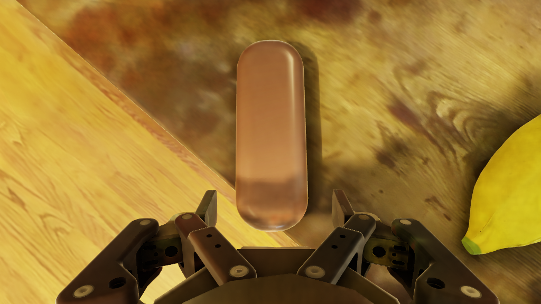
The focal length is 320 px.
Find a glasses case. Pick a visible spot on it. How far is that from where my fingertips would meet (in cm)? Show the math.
Where the fingertips would meet: pixel (273, 199), depth ≈ 20.9 cm
Glasses case: pixel (273, 124), depth ≈ 21.9 cm
Forward = object depth − fingertip depth = 21.9 − 20.9 = 1.0 cm
Right of the fingertips ≈ 0.0 cm
Down from the fingertips ≈ -5.0 cm
Distance = √(forward² + right² + down²) = √(1.0² + 0.0² + (-5.0)²) = 5.1 cm
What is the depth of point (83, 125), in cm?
105.1
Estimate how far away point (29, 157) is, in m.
1.031
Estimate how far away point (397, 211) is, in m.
0.235
